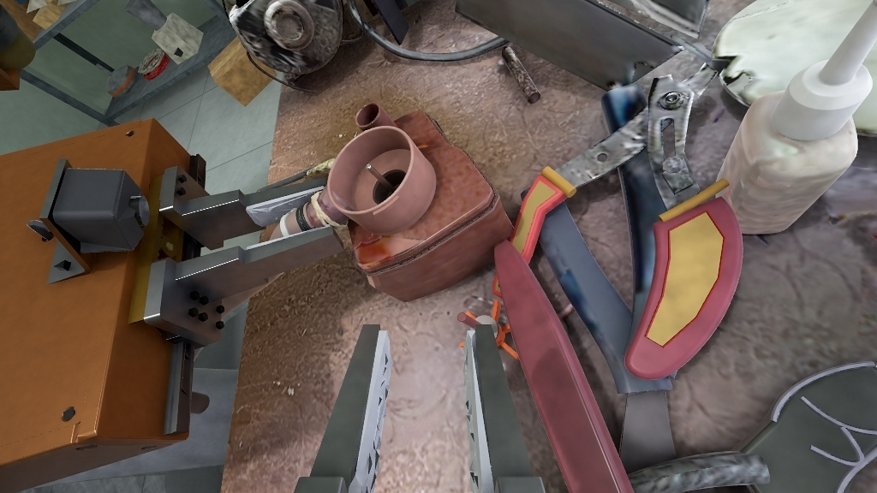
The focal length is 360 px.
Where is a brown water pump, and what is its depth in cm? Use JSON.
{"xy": [408, 240], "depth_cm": 15.9}
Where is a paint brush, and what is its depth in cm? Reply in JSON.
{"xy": [580, 447], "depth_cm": 12.1}
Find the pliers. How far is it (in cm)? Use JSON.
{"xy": [714, 237], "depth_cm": 13.3}
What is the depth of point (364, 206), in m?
0.17
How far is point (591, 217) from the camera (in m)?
0.18
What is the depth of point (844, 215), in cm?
14.2
